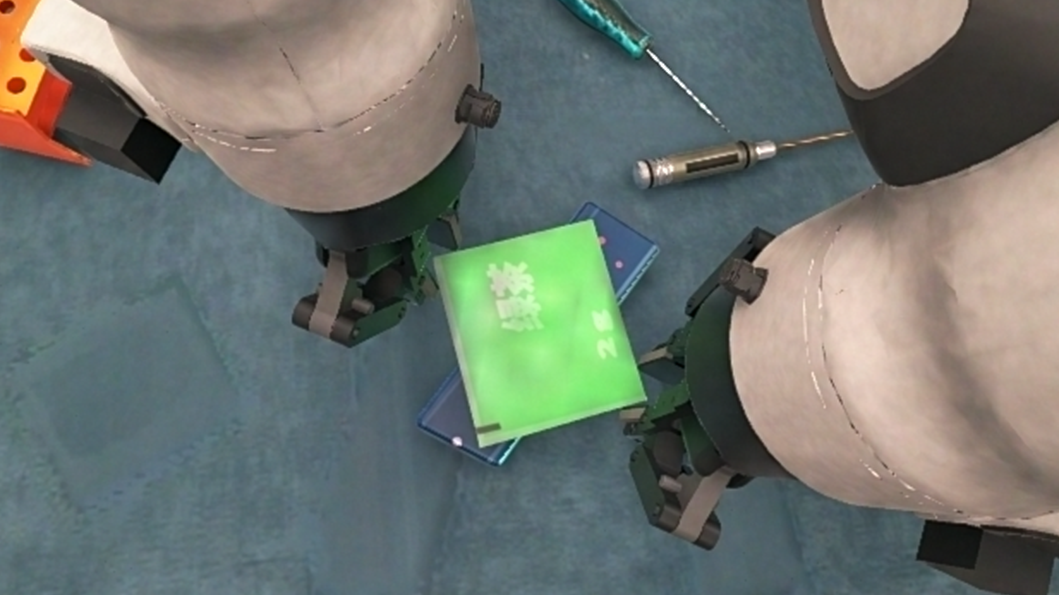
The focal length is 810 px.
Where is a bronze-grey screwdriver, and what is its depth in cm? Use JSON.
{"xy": [646, 168], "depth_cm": 50.3}
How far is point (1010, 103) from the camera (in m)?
0.13
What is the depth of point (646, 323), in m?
0.50
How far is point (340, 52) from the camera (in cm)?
17.1
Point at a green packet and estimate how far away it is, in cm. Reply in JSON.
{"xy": [527, 288], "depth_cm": 40.8}
